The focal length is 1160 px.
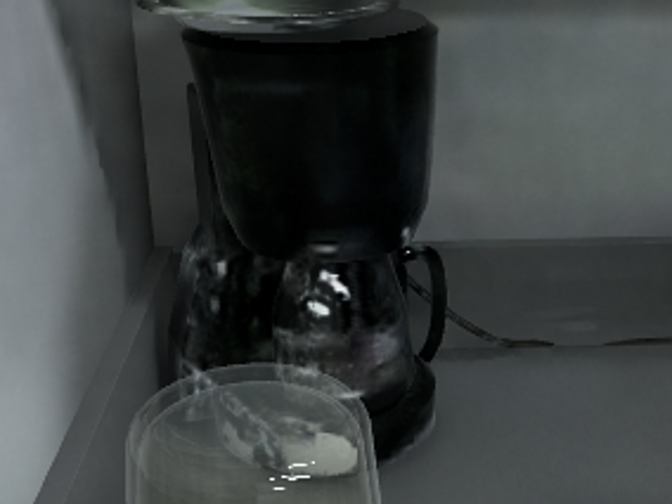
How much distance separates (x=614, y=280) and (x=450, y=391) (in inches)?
7.28

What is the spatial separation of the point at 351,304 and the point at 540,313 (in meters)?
0.270

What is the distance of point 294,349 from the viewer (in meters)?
0.855

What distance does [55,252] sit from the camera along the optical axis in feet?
2.386

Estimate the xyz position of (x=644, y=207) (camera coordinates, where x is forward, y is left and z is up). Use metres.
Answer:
(1.024, -0.277, 0.041)

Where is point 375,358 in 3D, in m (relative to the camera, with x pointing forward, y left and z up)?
(0.850, -0.029, -0.078)

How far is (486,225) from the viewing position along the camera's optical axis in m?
1.034

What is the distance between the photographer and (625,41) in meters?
0.972

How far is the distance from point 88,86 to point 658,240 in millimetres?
511

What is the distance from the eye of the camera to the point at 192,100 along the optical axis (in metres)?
0.890

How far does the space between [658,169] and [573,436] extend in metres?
0.263

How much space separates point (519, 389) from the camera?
98.4cm

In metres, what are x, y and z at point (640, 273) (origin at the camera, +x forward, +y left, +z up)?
(1.028, -0.274, -0.019)

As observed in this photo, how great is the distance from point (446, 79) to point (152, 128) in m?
0.253

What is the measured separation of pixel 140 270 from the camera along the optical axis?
38.77 inches

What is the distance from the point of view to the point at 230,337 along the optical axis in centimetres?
92.5

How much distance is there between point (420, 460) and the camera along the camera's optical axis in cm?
88.3
